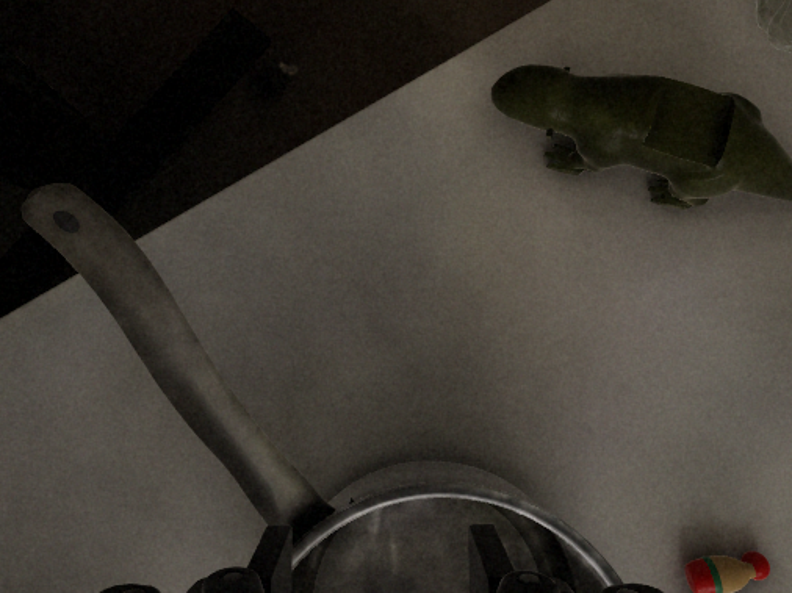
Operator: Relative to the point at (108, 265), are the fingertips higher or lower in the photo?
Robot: In the photo, the fingertips appear lower than the point at (108, 265).
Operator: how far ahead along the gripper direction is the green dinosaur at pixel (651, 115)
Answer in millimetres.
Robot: The green dinosaur at pixel (651, 115): 78 mm.
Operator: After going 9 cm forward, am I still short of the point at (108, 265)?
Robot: No
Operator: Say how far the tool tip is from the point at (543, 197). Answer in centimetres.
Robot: 20.1 cm, roughly.
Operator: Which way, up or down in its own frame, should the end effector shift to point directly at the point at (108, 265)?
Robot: The gripper should go up.
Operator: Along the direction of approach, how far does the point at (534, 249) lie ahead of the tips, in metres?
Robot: Around 0.139 m to go.
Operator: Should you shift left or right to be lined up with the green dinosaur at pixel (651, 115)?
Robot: Right, that's it.
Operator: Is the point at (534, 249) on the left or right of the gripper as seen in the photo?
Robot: Right, as far as I can tell.
